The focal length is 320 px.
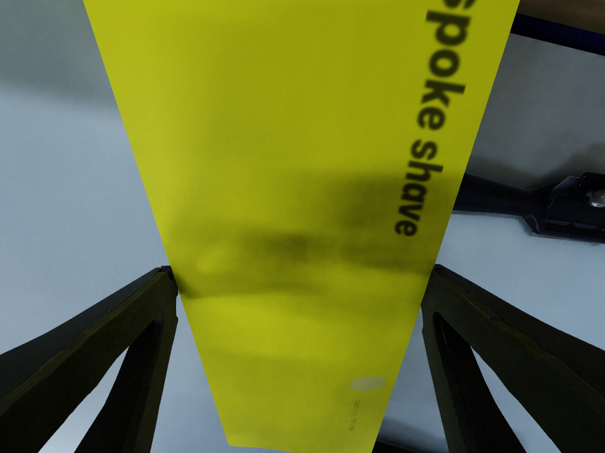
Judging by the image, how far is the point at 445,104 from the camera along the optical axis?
0.217 feet

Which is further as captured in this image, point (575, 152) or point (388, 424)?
point (388, 424)

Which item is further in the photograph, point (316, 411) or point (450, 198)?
point (316, 411)

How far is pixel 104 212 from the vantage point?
0.197 meters

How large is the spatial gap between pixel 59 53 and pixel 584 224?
336 millimetres

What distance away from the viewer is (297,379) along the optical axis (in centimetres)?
12.8

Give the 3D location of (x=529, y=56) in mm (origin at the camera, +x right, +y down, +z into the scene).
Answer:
(136, -102, 201)

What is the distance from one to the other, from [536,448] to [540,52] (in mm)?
277

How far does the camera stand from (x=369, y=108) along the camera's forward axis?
0.222ft

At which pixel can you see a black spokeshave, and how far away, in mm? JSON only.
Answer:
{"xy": [546, 206], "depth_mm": 204}

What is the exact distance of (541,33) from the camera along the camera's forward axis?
8.00 inches

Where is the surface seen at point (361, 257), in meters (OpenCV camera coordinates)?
(0.016, 0.009, 0.090)

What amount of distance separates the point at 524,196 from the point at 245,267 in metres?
0.189

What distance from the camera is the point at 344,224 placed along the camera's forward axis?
0.085 m

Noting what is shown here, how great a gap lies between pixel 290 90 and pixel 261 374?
10.8 centimetres

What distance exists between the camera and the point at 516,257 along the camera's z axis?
22.0 cm

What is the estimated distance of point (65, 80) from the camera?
18.5cm

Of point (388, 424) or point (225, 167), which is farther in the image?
point (388, 424)
